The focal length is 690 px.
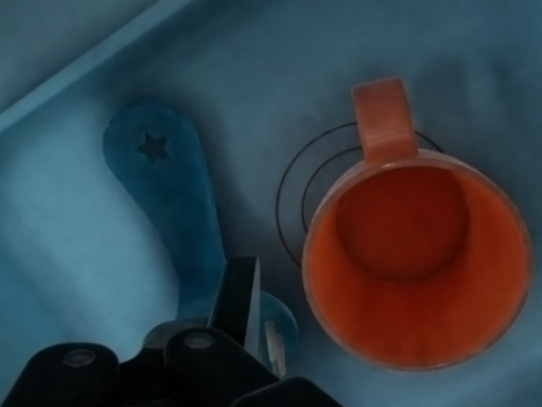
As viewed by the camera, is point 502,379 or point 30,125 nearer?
point 30,125

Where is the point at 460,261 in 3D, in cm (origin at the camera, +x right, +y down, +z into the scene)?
(5.8, 1.8, 21.1)

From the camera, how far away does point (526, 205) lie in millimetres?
211

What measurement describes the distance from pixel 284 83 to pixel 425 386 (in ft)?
0.369

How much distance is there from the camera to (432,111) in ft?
0.666

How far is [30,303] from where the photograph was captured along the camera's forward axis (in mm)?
212

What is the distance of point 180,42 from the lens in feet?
0.649

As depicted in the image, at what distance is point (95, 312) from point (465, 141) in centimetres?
13.0

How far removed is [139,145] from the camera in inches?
8.13

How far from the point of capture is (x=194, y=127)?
20.7 centimetres

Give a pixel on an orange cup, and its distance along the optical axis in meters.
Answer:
(399,278), 0.218 meters

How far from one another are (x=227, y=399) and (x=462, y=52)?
0.135 metres

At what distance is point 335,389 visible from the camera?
0.773 feet

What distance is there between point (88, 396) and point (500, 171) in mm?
148

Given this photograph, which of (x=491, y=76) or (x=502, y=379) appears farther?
(x=502, y=379)

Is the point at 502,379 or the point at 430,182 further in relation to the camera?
the point at 502,379

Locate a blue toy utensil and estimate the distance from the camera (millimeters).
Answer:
(193,221), 213 millimeters

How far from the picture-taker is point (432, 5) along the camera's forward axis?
19.2 centimetres

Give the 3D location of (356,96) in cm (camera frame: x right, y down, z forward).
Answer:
(2.2, -2.7, 17.4)
